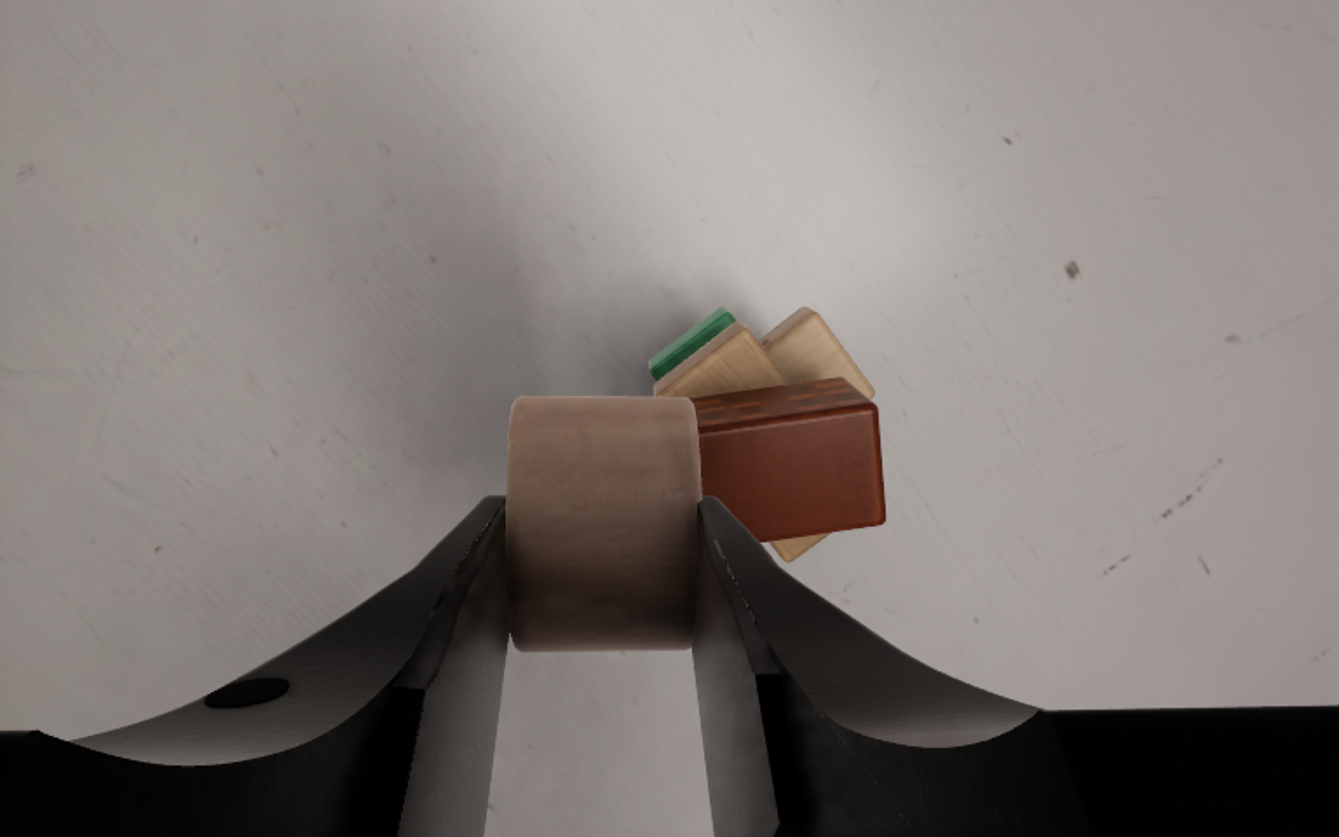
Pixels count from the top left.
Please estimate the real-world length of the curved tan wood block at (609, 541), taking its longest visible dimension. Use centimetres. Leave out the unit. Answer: 4.1
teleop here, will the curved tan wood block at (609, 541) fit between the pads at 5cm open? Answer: Yep.
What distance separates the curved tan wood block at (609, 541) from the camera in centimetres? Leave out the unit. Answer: 13.0
